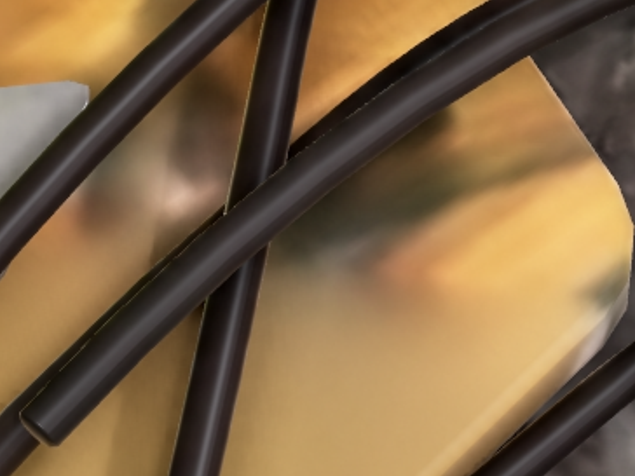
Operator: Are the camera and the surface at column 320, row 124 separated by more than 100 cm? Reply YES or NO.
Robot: NO.
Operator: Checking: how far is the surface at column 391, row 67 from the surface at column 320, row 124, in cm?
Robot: 1.3 cm.
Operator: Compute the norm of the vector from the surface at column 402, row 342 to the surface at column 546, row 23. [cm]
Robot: 5.0 cm.
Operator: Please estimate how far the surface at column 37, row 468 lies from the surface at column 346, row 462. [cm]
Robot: 4.0 cm.
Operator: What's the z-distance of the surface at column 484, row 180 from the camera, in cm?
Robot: 78.4 cm.
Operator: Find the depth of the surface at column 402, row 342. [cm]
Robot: 77.3 cm.
